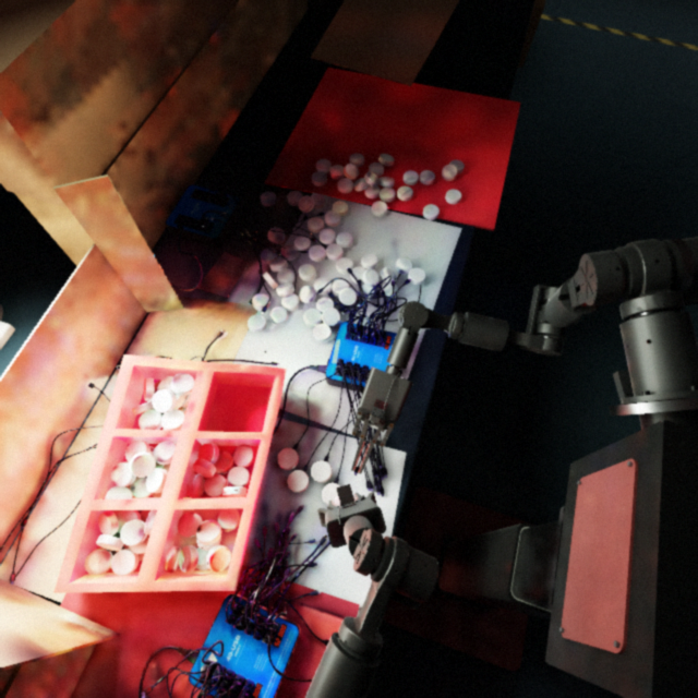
the charging equipment at column 356, row 347 distance to camera (metres): 1.179
estimated depth of the surface at column 242, row 402 (metres): 1.093
lens-to-surface at column 277, row 637 distance (metres): 0.899
the disc at column 320, row 255 z distance from camera (metres): 1.339
further back: the surface at column 201, row 231 or the surface at column 60, row 325: surface at column 201, row 231
depth of the surface at column 386, row 207 (metres): 1.420
the surface at column 381, row 348 distance to camera (metres): 1.178
